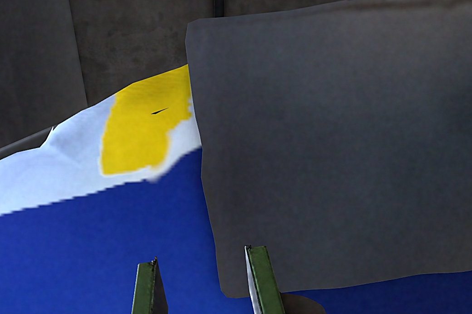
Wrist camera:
The sideways and vertical offset from the gripper's axis to the point at (464, 145) is 127 mm right and 31 mm up.
Relative to the gripper, the point at (100, 128) is on the left.
Viewed through the wrist-mounted camera, the point at (100, 128) is displaced vertically from the gripper's boresight by 40 mm up.
